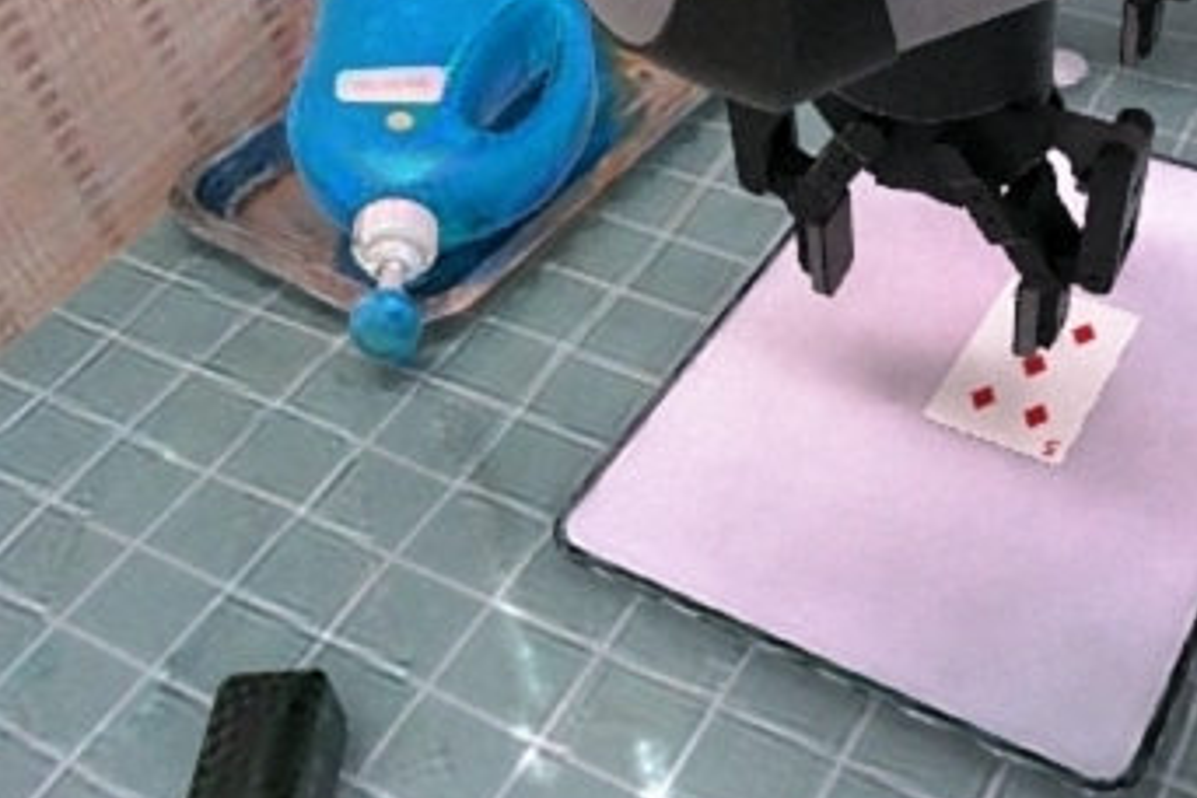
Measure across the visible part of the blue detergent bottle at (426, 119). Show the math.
Physical span ≈ 12.8 cm
Opposite edges: (294, 92), (580, 152)
Apparent span = √((580 - 294)² + (152 - 92)²) = 292 px
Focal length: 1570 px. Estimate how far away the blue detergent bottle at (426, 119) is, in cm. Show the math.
Distance = focal length · physical span / apparent span = 1570 · 12.8 / 292 = 68.8 cm
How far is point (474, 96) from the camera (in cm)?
70.2
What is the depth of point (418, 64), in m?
0.70
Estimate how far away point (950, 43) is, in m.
0.43
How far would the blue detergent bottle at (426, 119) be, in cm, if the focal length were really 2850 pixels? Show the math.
Distance = focal length · physical span / apparent span = 2850 · 12.8 / 292 = 124.9 cm
